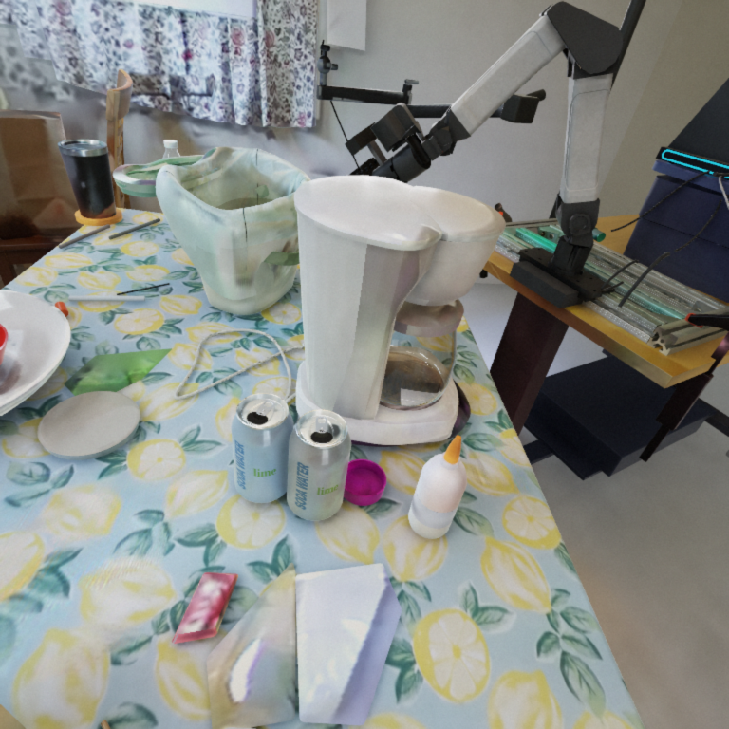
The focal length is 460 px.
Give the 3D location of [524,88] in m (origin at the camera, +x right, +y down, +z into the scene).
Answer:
(0.769, -1.325, 2.188)

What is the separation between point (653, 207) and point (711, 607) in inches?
44.94

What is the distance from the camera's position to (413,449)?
0.626 meters

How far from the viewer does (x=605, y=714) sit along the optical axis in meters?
0.403

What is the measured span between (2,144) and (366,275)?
164.7cm

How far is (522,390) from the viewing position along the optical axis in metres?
1.042

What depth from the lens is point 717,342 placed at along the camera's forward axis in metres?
0.841

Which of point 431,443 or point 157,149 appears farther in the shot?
point 157,149

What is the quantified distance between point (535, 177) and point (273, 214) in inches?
86.53

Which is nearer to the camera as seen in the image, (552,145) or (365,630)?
(365,630)

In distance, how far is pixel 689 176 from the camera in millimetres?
971

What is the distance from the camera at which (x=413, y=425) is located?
597 mm

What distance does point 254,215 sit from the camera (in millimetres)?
692

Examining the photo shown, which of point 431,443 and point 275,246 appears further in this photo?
point 275,246

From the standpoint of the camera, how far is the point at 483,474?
60.6 centimetres

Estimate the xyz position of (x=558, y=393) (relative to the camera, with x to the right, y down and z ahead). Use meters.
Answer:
(0.635, 0.095, 1.490)

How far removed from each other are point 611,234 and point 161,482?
4.246 ft
